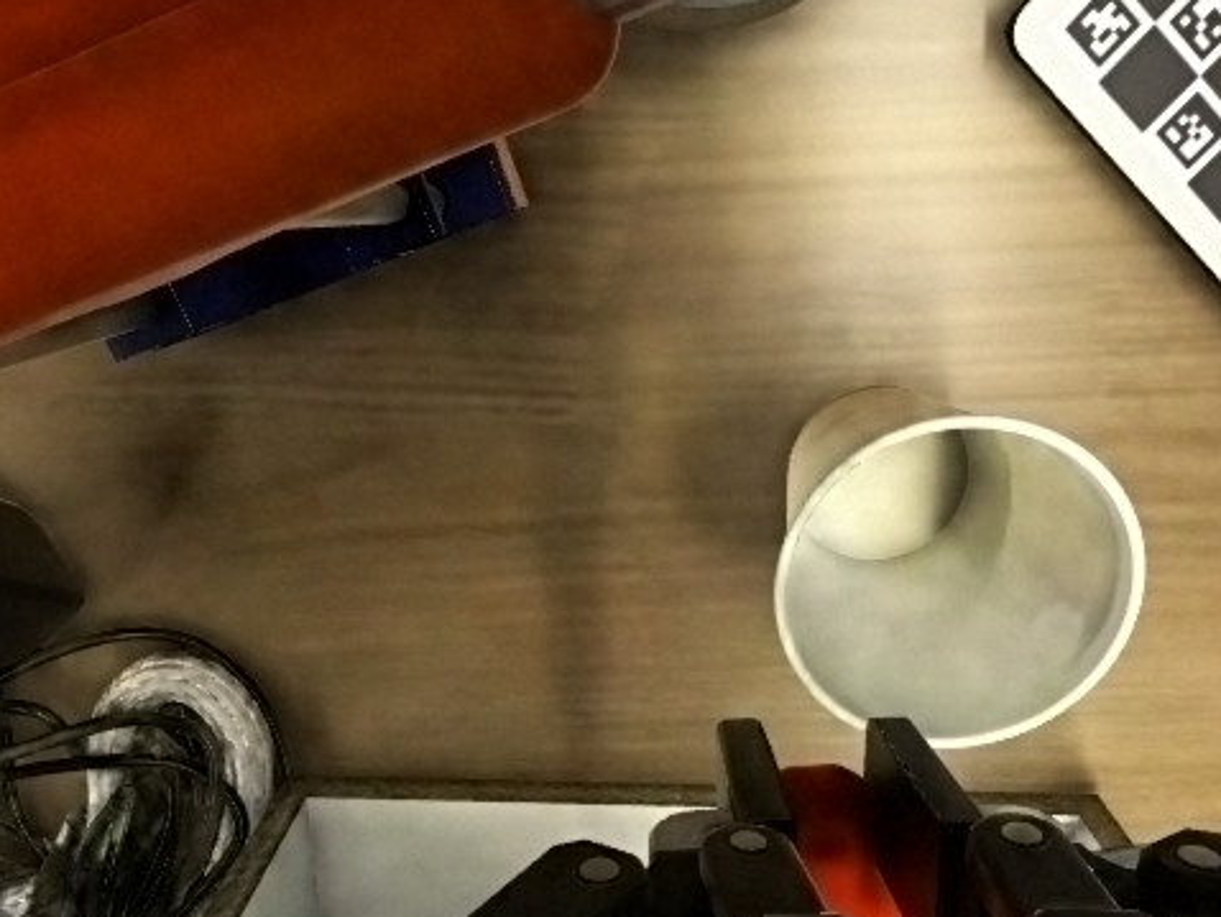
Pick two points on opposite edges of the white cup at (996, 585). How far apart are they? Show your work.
Actual size ≈ 8.9 cm
Endpoints: (784, 538), (1136, 616)
Size in the image = √((1136 − 784)² + (616 − 538)²) = 361 px
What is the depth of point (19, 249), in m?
0.10
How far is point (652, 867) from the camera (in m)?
0.13
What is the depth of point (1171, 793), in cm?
40.1
